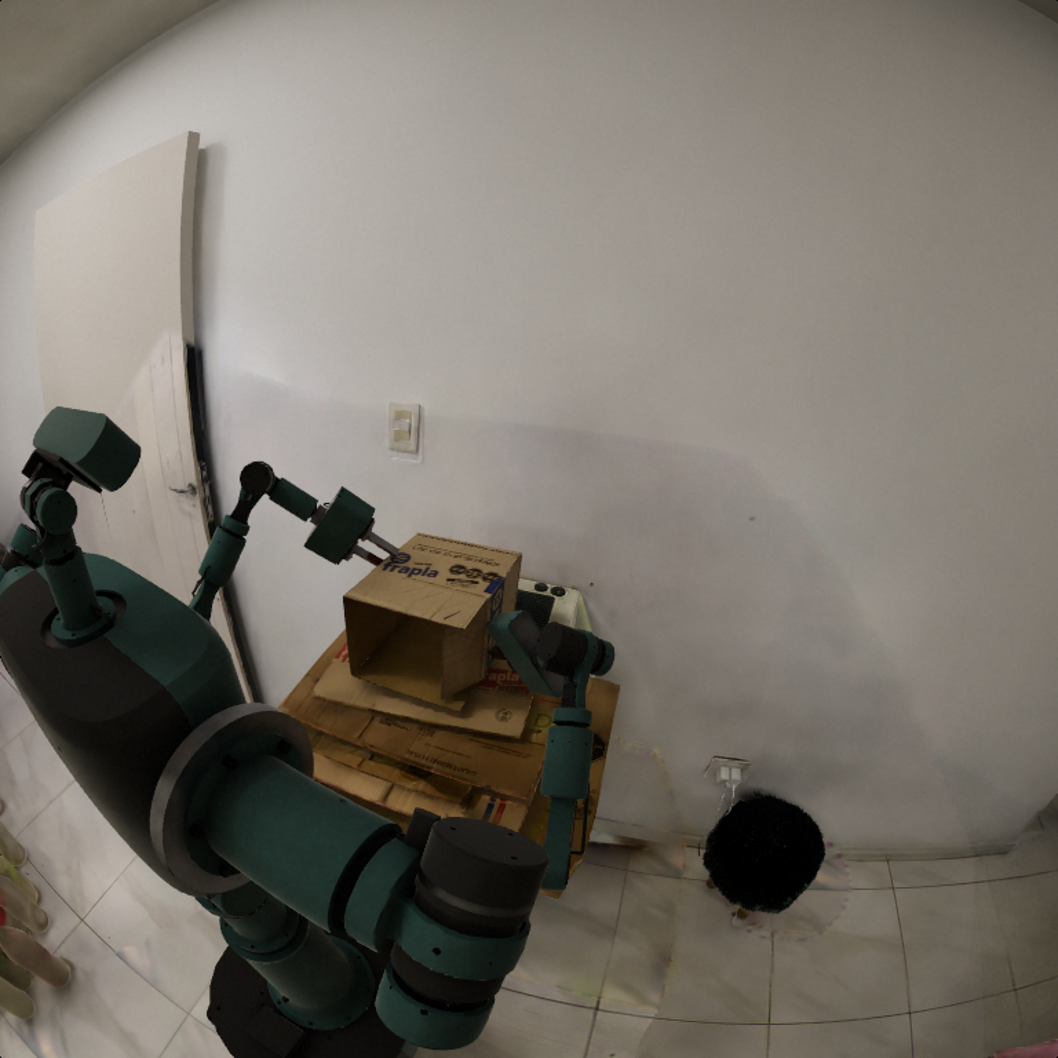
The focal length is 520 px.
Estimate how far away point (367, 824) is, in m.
0.28
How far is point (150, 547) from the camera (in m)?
1.48
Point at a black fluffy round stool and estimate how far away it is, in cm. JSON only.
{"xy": [770, 868], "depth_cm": 102.7}
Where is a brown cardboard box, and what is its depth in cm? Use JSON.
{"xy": [413, 609], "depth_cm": 80.2}
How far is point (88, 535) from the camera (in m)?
1.58
